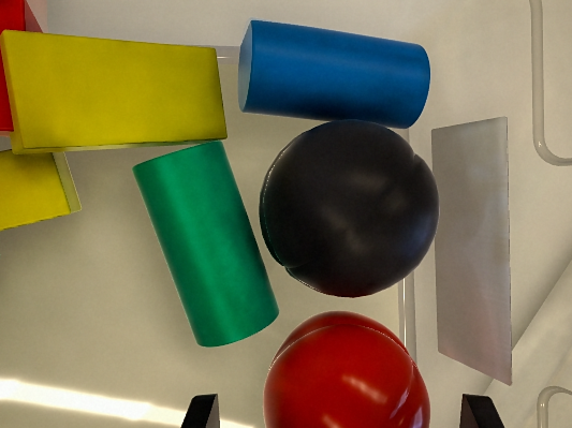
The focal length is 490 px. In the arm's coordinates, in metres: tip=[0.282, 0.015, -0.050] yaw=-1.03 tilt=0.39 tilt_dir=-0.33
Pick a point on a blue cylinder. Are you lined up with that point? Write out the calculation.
Blue cylinder: at (397, 96)
Spot straight below the gripper: (311, 365)
Offset right in the image ~ 0.021 m
Offset up in the image ~ 0.098 m
Image right, in the arm's axes = (cos(yaw), sin(yaw)) = (cos(-1.03), sin(-1.03)) = (0.515, -0.857)
Image up, in the arm's axes = (-sin(yaw), cos(yaw)) = (0.857, 0.515)
Move = offset right * image right + offset up * image up = 0.021 * (0.515, -0.857) + 0.098 * (0.857, 0.515) = (0.095, 0.032) m
New position = tip + move = (0.282, 0.015) + (0.095, 0.032) = (0.377, 0.047) m
Length of the move = sqrt(0.095**2 + 0.032**2) = 0.100 m
Lined up (within 0.02 m)? 0.100 >= 0.02, so no
